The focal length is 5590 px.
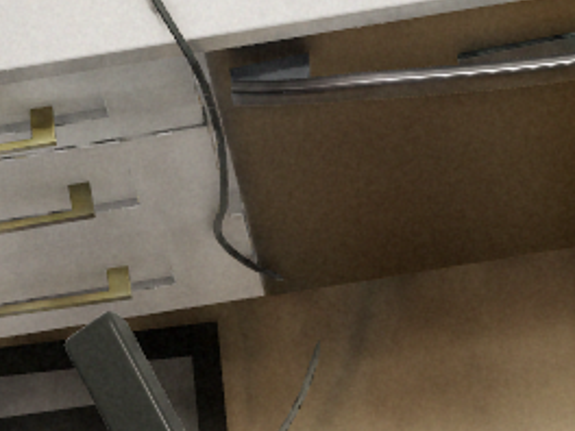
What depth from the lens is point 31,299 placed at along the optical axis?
4839 mm

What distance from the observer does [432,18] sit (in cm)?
421.2

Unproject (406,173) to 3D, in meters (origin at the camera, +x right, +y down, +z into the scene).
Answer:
(0.098, -0.035, 4.594)

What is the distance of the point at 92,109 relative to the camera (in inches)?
169.73

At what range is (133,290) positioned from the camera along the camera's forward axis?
4.835 meters

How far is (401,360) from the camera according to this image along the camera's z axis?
16.488 feet

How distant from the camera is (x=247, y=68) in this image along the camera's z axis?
4.229 metres

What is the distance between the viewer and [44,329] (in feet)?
16.114

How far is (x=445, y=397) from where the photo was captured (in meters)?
5.014

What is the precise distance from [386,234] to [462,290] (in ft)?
0.965

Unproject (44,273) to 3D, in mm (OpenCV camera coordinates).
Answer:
(-207, 49, 4769)

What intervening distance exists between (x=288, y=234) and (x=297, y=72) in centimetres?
50.7

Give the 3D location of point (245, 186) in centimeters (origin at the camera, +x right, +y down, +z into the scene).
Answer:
(-3.5, -2.4, 456.1)

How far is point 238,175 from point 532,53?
1.087 ft

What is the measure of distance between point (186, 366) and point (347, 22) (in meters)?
0.932

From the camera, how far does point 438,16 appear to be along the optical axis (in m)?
4.209
